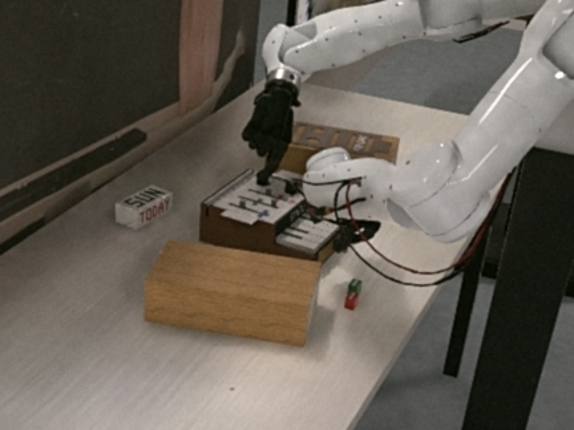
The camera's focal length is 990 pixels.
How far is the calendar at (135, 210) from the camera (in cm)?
198.0
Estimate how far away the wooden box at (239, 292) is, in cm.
160.0
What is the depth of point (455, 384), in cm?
285.1
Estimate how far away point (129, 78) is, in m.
2.104
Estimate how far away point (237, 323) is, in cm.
160.0
